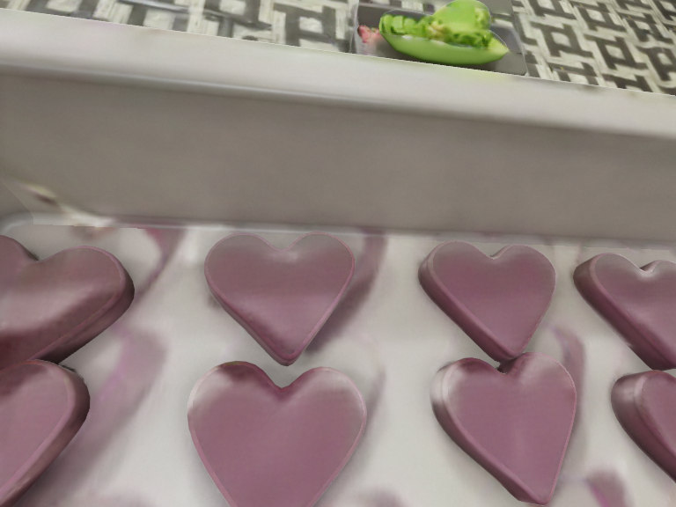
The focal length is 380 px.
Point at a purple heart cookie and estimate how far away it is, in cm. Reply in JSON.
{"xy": [469, 278], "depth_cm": 12.3}
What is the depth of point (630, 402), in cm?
11.7
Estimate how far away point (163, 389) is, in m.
0.100
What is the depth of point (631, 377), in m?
0.123
